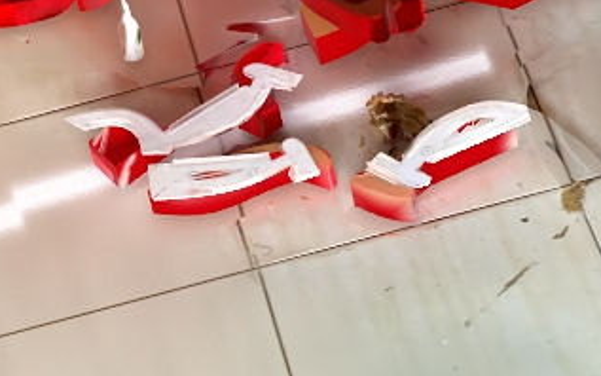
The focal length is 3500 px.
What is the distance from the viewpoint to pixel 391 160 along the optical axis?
444.9cm

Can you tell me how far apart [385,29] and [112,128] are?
38.2cm

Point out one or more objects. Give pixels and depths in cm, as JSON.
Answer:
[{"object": "white red elongated strip", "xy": [173, 171], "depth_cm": 450.9}]

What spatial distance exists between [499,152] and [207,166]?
374mm

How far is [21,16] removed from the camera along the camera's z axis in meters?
4.86

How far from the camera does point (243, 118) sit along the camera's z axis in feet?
14.96

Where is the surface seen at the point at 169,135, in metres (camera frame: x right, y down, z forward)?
(-0.170, -0.068, 4.564)

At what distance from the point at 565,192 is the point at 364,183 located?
25.3cm

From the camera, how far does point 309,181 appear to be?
4.51m

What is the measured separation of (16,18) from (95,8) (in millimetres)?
111

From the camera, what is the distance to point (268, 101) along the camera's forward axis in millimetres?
4613

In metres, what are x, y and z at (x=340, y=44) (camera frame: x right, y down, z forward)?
(0.053, -0.191, 4.685)

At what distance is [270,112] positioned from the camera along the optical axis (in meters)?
4.58

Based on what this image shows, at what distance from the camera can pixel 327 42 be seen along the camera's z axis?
4.67m

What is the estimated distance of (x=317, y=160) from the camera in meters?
4.48
